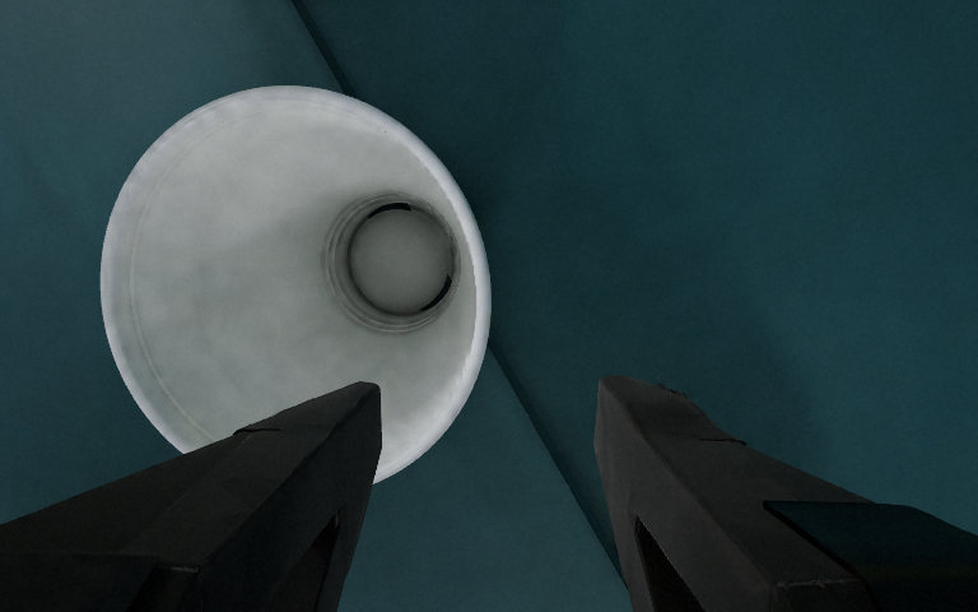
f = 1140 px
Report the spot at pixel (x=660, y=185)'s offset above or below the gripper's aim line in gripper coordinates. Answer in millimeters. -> 20 millimeters down.
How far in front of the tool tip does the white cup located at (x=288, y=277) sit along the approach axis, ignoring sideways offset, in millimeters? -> ~110 millimeters.
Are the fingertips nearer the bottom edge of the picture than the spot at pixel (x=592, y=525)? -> No.
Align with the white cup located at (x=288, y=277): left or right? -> Left.
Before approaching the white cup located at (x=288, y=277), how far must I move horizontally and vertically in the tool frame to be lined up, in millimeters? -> 51 millimeters to the left, 39 millimeters down.
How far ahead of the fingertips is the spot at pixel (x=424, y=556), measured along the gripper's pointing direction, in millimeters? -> ~96 millimeters.
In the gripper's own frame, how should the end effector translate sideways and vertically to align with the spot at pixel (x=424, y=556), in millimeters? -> 18 millimeters to the left, 117 millimeters down.
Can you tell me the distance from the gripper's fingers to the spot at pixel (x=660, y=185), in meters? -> ~0.131 meters.
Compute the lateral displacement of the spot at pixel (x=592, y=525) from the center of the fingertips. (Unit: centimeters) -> 2.6 centimeters to the right.
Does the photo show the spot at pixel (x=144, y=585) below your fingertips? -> Yes.
